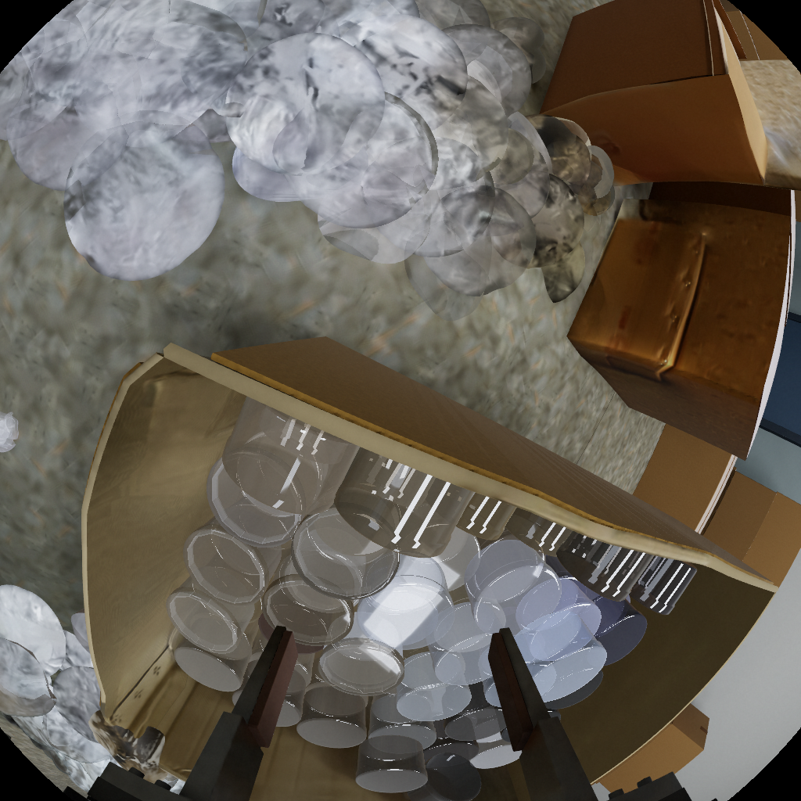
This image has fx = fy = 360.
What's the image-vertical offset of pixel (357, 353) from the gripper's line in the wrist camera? 108 mm up in the wrist view.
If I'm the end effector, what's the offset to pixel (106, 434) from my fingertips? 144 mm left, 73 mm up and 34 mm forward, gripper frame.
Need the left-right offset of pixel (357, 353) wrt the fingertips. Roughly 38 mm left for pixel (357, 353).
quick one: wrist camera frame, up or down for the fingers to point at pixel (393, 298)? It's up.
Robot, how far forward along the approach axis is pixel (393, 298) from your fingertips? Something like 343 mm.
